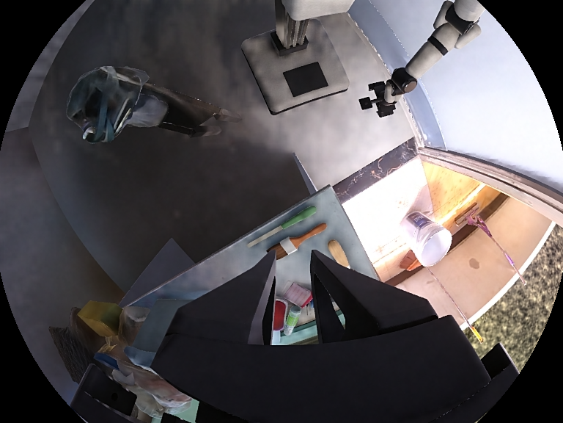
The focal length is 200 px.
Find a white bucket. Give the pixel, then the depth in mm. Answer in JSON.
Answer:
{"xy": [437, 239], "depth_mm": 1218}

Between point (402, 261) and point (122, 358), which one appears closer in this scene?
point (122, 358)

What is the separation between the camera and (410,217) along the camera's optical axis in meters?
1.315

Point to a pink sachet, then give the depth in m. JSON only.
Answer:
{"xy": [301, 299], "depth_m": 0.474}

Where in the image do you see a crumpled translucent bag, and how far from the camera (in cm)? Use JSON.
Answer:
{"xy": [95, 102], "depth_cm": 44.8}

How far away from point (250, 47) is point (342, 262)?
42.70 inches

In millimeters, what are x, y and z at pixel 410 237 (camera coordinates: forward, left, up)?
(1237, -951, -191)

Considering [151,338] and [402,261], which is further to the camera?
[402,261]

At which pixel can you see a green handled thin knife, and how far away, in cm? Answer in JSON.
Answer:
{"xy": [311, 210], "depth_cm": 37.8}

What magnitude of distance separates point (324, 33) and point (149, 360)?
1.474 m

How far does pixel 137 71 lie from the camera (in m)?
0.536

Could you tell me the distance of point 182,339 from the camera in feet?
0.100

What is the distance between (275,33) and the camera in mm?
692

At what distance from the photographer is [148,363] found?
0.934ft

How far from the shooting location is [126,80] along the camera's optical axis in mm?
480

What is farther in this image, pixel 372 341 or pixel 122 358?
pixel 122 358

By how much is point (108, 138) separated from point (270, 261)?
838 millimetres

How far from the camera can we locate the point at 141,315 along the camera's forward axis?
522mm

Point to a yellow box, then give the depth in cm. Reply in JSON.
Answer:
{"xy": [102, 311], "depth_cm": 50.0}

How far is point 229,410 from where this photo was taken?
21mm

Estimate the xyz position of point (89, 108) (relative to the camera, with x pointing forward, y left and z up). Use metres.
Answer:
(0.440, 0.756, 0.406)

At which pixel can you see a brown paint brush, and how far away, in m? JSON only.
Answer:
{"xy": [286, 250], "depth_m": 0.413}

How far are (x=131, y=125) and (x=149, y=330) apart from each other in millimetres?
800
